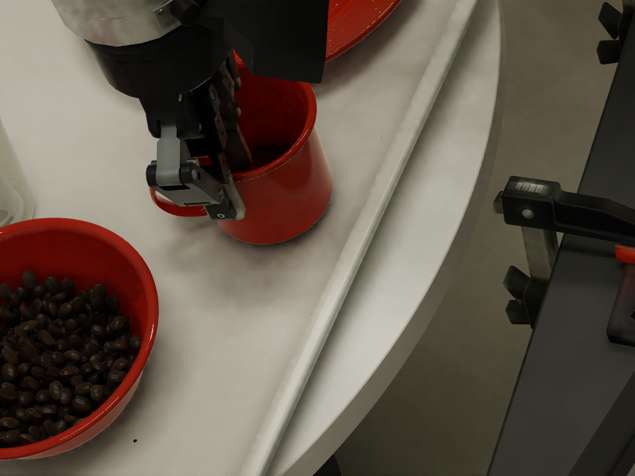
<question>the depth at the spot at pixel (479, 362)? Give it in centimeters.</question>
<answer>186.6 cm</answer>
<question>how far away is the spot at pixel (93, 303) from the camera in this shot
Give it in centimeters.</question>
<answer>106.3 cm</answer>
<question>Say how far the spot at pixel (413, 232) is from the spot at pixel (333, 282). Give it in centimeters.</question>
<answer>7.4 cm</answer>
